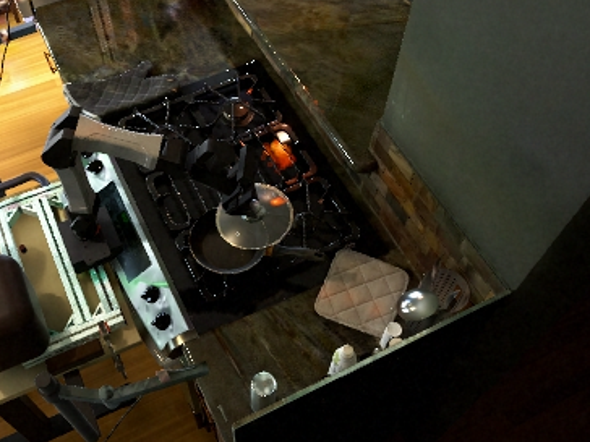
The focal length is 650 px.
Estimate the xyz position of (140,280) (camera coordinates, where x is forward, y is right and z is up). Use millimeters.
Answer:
(1698, -412, -159)

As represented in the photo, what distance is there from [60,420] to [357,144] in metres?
1.437

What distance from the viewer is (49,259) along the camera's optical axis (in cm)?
179.2

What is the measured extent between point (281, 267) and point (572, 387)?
1491 mm

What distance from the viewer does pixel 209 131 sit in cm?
189.5

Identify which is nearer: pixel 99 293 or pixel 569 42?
pixel 569 42

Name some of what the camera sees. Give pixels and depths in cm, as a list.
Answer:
- stovetop (312,167): 185.1 cm
- glass lid (269,233): 156.0 cm
- beige quilted pot holder (350,303): 165.6 cm

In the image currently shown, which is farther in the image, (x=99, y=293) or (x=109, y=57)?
(x=109, y=57)

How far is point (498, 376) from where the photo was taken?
1.575m

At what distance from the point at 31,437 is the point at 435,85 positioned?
174.7cm

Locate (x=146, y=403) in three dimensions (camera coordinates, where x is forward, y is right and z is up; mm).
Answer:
(2401, -558, -689)

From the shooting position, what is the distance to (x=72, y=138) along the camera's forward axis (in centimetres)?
131.4

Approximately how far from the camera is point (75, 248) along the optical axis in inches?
67.15

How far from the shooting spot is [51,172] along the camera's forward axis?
2.937 m

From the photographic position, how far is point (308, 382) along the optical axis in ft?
5.078

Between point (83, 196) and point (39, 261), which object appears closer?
point (83, 196)

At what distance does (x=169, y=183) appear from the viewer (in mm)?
1832

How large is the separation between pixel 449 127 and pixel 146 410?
1.626 m
